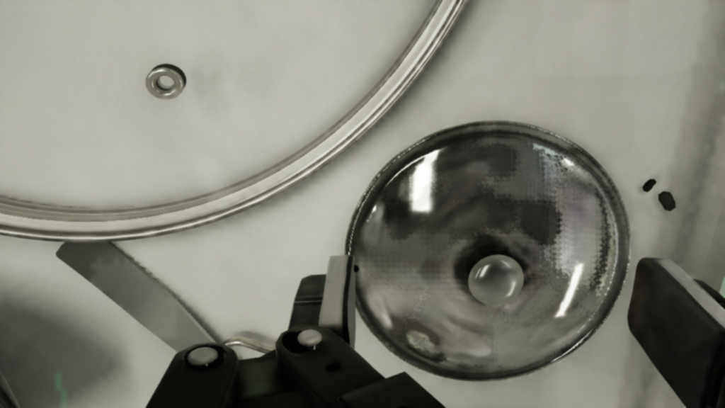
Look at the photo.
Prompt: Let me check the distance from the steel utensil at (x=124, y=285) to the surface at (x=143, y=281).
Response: ~0.6 centimeters

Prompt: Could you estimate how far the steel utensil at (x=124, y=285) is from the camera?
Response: ~20.0 centimeters

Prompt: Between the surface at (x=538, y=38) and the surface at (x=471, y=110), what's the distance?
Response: ~2.7 centimeters

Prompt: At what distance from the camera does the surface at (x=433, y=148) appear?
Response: ~18.3 centimeters

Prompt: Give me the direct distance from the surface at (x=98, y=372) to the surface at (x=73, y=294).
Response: ~3.0 centimeters

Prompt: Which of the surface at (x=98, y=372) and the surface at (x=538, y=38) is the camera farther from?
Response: the surface at (x=98, y=372)

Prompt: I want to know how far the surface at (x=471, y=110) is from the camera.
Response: ~18.0 centimeters

